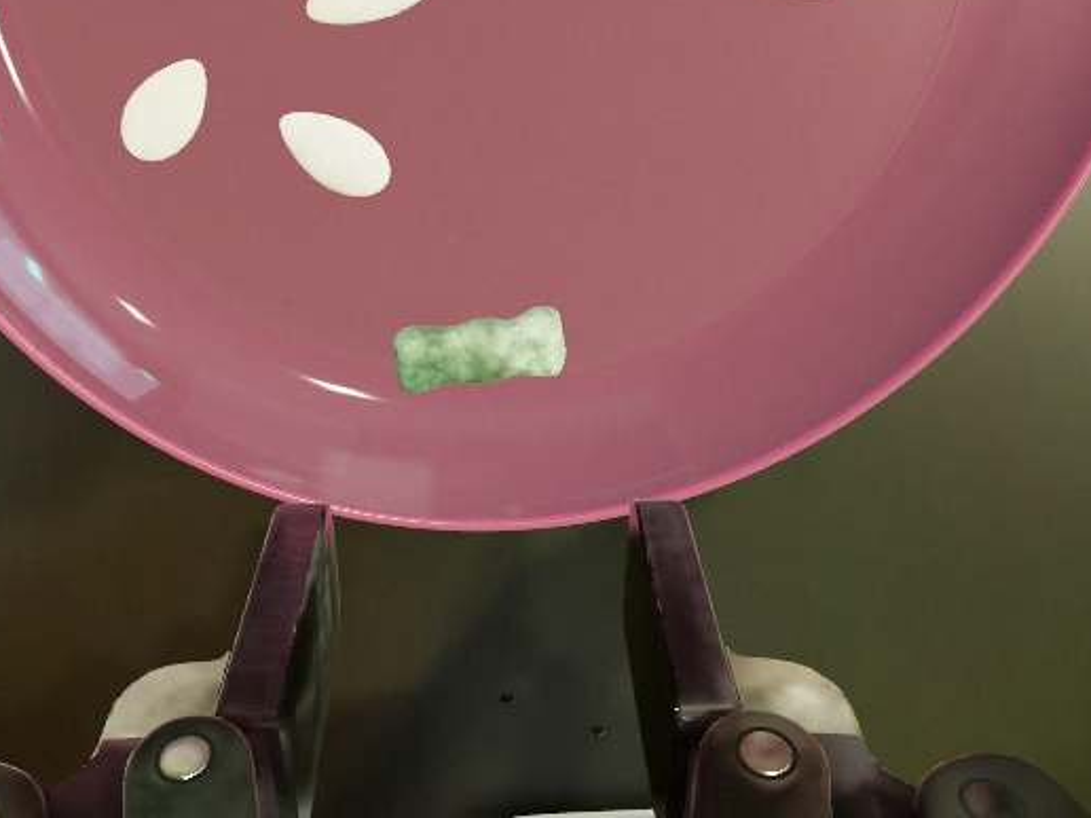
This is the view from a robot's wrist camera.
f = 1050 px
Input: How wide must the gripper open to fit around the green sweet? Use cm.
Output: 1.2 cm
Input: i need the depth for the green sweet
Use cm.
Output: 18.1 cm
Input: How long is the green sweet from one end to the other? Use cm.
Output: 3.0 cm
